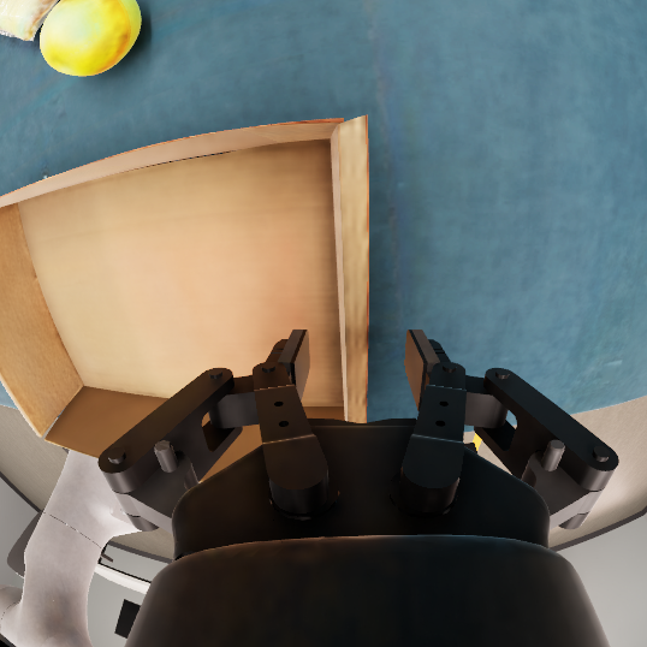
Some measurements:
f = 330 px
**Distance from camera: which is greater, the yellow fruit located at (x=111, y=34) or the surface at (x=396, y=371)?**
The surface at (x=396, y=371).

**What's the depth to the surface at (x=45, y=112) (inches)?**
Around 7.3 inches.

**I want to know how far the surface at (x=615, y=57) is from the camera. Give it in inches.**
Around 4.9 inches.

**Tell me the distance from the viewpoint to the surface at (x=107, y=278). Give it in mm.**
Around 270 millimeters.

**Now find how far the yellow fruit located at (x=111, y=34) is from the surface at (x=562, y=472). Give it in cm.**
Around 30.1 centimeters.

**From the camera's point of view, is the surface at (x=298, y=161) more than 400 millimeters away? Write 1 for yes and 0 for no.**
0

